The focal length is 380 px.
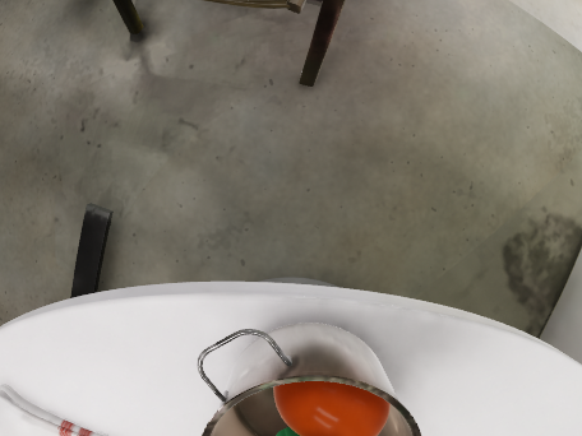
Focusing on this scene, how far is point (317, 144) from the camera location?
0.881 meters

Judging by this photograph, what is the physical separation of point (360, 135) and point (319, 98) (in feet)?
0.431

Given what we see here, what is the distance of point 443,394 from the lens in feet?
0.645

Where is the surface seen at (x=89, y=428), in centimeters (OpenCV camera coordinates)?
(-13.7, 14.2, 20.4)

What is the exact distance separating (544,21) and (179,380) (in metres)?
1.239

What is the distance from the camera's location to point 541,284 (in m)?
0.896

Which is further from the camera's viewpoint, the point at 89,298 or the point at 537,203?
the point at 537,203

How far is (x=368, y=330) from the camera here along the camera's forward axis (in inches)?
7.65

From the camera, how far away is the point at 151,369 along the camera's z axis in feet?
0.652

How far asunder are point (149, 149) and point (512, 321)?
1.070 metres

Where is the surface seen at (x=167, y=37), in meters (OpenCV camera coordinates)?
(-0.317, -0.465, 0.866)

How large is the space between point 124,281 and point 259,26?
735mm

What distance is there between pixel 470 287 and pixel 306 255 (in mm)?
438

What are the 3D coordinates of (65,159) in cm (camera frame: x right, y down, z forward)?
(-60.8, -15.9, 89.3)

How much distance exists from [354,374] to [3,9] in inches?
56.06

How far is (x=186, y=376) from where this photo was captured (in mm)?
199

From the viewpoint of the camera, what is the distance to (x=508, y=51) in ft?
2.797

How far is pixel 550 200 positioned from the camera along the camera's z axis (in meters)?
0.879

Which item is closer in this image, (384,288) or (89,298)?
(89,298)

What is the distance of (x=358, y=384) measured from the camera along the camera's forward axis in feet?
0.414
